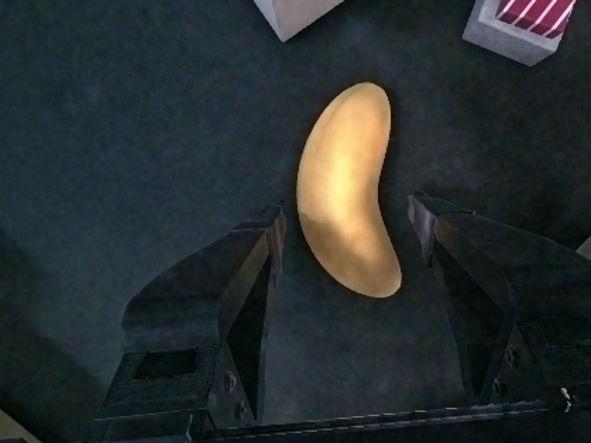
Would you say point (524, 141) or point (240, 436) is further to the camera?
point (524, 141)

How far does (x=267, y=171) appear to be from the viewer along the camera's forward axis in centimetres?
17.4

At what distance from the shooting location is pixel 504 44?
0.149 metres

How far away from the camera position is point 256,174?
175mm

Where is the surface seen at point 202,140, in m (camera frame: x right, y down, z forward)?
(-0.040, -0.038, 0.176)

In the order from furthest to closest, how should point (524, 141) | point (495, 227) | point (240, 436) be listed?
point (524, 141)
point (495, 227)
point (240, 436)

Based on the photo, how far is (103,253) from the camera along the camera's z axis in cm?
18.5

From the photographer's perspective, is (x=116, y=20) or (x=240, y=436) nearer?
(x=240, y=436)

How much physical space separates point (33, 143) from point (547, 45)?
22.8 cm

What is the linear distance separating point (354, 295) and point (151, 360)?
4.39 inches

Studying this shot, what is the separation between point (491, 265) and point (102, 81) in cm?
17.9

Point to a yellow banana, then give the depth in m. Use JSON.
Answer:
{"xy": [346, 195], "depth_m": 0.137}

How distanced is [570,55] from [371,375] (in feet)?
0.584

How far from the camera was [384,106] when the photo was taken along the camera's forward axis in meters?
0.142

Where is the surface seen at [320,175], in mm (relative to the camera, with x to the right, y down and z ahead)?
(11, -18, 139)

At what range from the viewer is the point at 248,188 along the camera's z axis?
0.176m

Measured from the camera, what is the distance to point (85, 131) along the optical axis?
181 millimetres

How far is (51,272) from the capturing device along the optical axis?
0.188 meters
